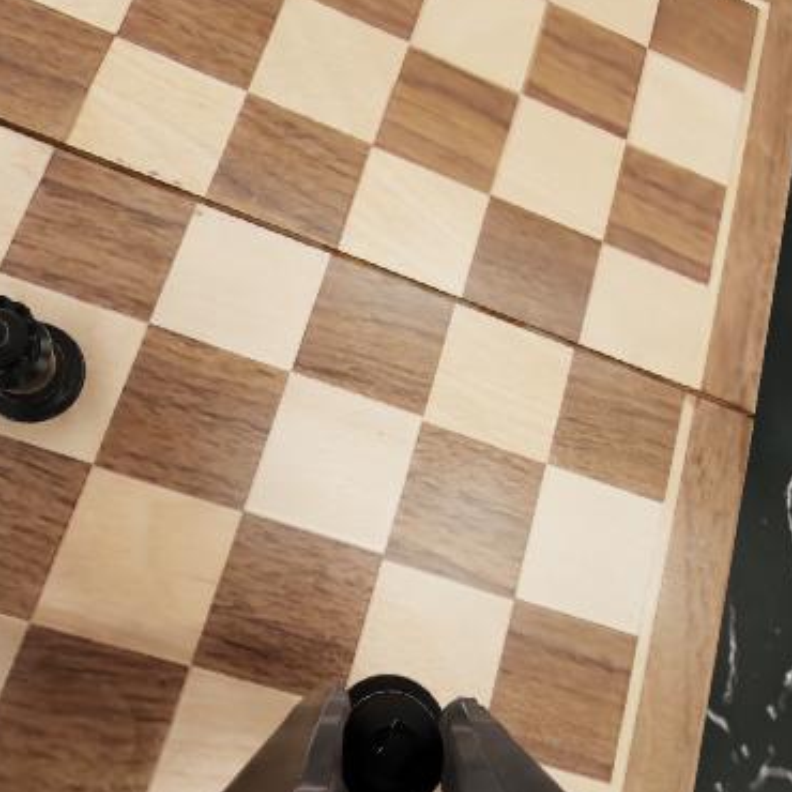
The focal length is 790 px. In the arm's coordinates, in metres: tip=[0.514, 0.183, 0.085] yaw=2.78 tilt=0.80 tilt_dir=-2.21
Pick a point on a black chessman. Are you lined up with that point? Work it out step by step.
Black chessman: pixel (24, 349)
Going straight down, the gripper lands at: (312, 626)
Gap right in the image ≈ -0.051 m
Gap up in the image ≈ 0.045 m
Image right, in the arm's axes = (cos(yaw), sin(yaw)) = (cos(2.78), sin(2.78)) = (-0.935, 0.354)
Image up, in the arm's axes = (-sin(yaw), cos(yaw)) = (-0.354, -0.935)
Move = gap right × image right + gap up × image up = -0.051 × (-0.935, 0.354) + 0.045 × (-0.354, -0.935) = (0.032, -0.060) m
Goal = tip + move = (0.514, 0.183) + (0.032, -0.060) = (0.546, 0.123) m
Distance to move = √(0.032² + (-0.060)²) = 0.068 m
Lined up (within 0.02 m)? 0.068 ≥ 0.02, so no
